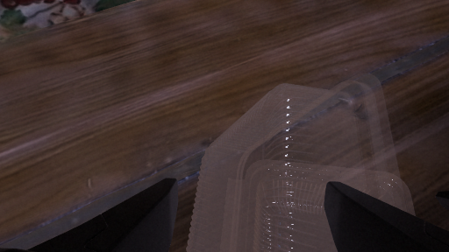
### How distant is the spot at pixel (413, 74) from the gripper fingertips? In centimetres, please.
34.3 centimetres

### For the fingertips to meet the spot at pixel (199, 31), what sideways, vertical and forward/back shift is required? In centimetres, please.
4.6 centimetres to the left / 5.5 centimetres up / 32.0 centimetres forward

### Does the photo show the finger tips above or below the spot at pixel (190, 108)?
Below

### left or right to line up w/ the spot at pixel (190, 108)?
Left

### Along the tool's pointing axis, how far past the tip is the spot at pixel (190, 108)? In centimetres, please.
23.0 centimetres

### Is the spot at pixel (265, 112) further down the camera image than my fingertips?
No

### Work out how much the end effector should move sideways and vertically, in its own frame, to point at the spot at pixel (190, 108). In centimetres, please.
4.9 centimetres to the left / 2.4 centimetres down

